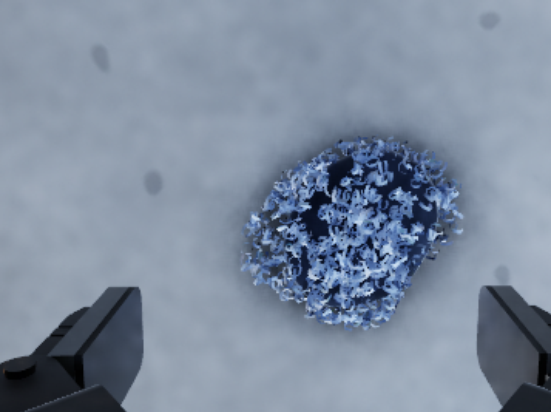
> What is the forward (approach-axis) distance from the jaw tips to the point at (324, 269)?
Looks like 45 millimeters.
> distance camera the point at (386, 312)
Depth: 199 millimeters.
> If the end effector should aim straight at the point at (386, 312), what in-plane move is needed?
Translate 27 millimeters right and 21 millimeters down.
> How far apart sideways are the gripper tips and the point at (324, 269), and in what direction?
Approximately 5 millimeters right.
